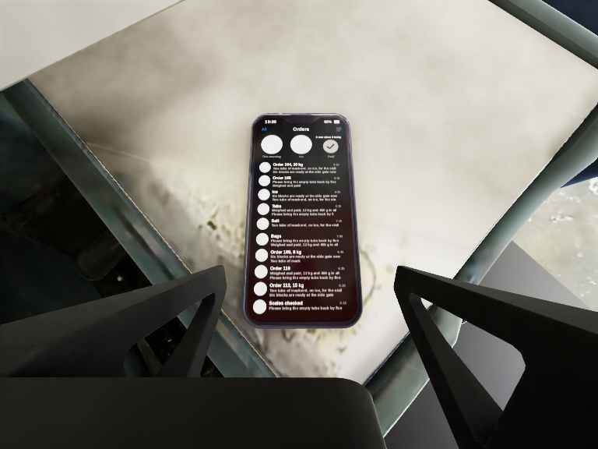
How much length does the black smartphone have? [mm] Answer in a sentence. End to end, the black smartphone spans about 148 mm.
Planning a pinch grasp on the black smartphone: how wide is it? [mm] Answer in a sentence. The width across the black smartphone works out to 73 mm.
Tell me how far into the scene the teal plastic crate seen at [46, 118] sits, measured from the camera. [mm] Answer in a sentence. The photo places the teal plastic crate seen at [46, 118] at a depth of 162 mm.
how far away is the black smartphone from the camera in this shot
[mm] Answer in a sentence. The depth at the black smartphone is 139 mm.
